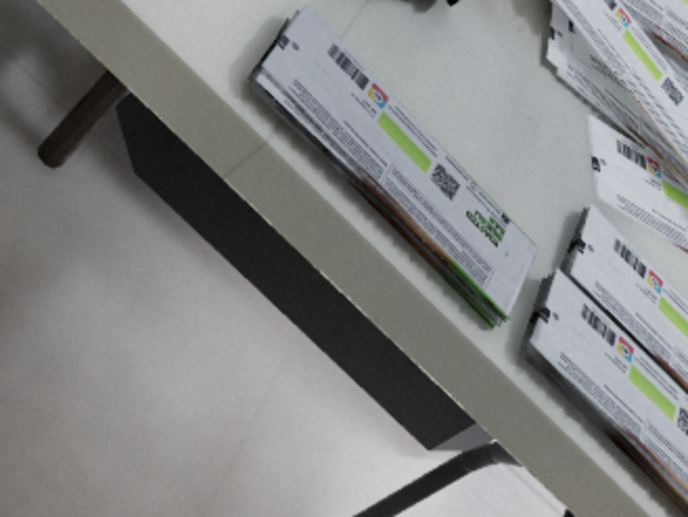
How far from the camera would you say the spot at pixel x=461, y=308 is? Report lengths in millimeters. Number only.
1121
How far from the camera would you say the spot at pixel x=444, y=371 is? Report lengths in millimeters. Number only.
1131
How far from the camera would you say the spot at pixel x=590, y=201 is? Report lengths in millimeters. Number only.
1284
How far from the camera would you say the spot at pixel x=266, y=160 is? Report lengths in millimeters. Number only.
1078
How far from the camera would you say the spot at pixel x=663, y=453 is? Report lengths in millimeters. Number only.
1164
